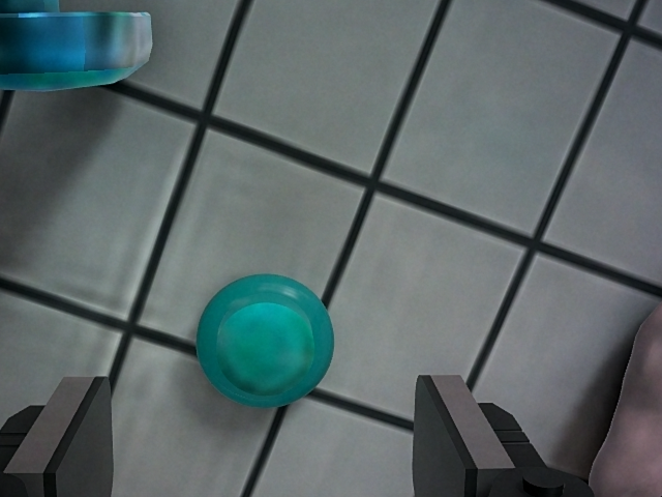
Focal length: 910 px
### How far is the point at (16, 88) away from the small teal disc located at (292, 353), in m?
About 0.077 m

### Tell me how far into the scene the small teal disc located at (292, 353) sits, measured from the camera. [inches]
About 7.4 in

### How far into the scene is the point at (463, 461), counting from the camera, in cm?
About 12.1 cm

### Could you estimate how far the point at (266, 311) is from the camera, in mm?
About 187 mm

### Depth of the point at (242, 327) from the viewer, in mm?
About 187 mm

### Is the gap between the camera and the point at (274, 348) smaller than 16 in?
Yes

